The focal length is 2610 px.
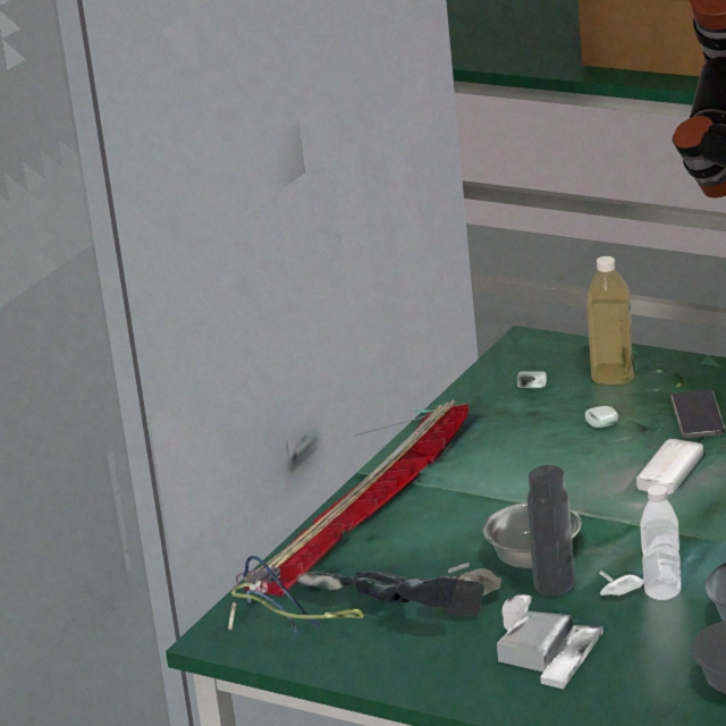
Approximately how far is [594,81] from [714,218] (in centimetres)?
77.7

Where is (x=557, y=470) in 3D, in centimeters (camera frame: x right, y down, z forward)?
(29.9, 16.5, 400.5)

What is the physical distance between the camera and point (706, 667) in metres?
3.75

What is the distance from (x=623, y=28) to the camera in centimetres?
606.2

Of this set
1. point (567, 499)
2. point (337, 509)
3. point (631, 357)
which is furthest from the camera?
point (631, 357)

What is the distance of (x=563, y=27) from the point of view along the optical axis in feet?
21.04

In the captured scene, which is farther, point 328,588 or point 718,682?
point 328,588

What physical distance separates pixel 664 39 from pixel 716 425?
5.782ft

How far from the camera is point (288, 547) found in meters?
4.22

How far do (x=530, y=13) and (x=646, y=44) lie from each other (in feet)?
1.83

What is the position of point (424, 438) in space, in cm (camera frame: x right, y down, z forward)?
(10.7, 13.1, 452.7)

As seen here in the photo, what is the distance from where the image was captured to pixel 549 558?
4.03m

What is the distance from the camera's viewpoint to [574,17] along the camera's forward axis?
6472 millimetres

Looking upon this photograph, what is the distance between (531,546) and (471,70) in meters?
2.37

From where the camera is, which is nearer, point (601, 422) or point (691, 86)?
point (601, 422)

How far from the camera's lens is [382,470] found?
440.5cm

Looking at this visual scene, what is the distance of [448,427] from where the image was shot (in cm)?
453.3
